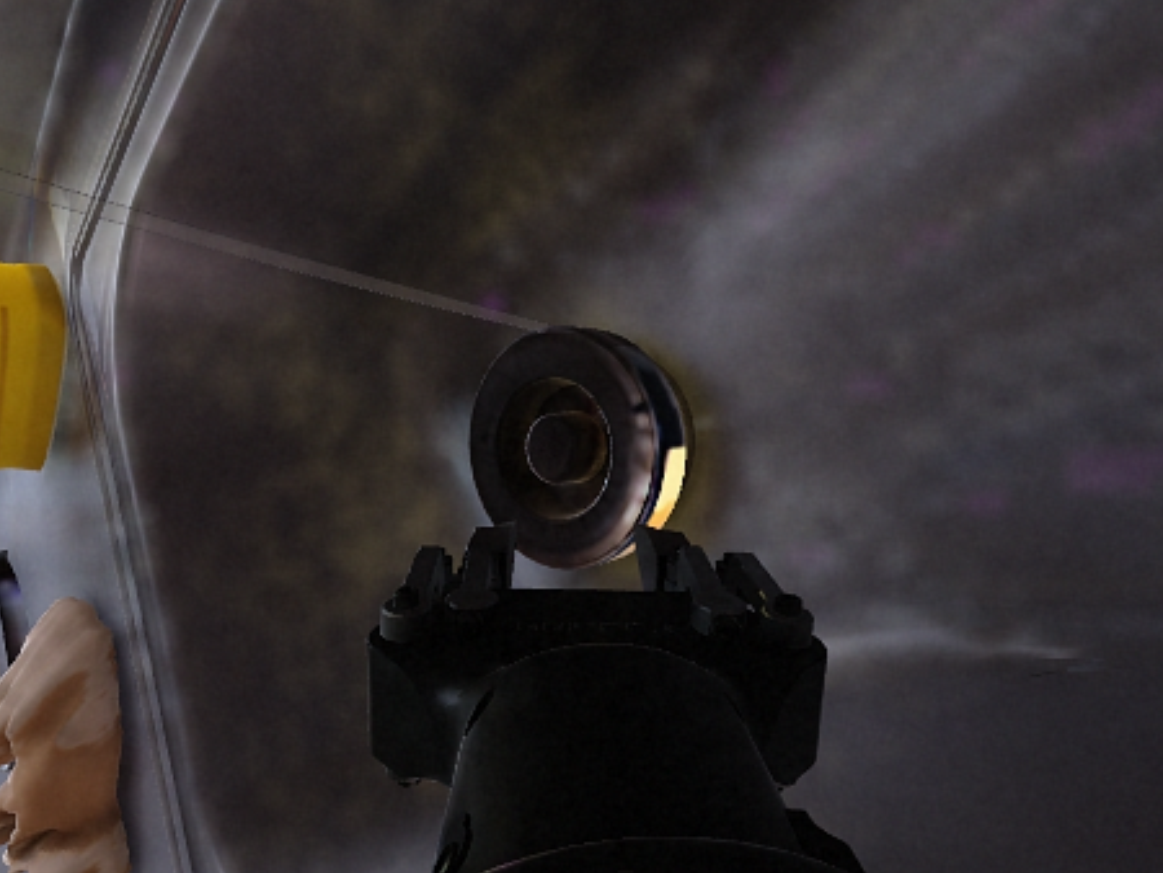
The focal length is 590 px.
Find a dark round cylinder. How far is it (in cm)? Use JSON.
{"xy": [582, 463], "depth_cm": 34.0}
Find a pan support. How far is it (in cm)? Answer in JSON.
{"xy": [11, 608], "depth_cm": 48.3}
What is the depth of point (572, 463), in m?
0.338
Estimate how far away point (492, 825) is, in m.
0.064
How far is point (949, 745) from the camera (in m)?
0.199
